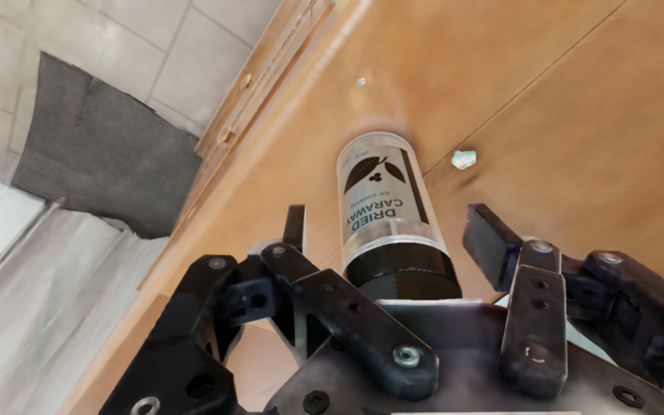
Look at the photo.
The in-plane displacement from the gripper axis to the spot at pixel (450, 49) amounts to 1.2 in right and 2.9 in up.
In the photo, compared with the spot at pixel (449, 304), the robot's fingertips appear higher.
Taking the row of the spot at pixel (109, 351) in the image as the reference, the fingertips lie above it.
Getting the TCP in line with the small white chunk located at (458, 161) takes 1.7 in right and 0.7 in up.
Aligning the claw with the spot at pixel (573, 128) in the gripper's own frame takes 4.1 in right and 1.4 in up.
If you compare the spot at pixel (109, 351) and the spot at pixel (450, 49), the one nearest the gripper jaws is the spot at pixel (450, 49).
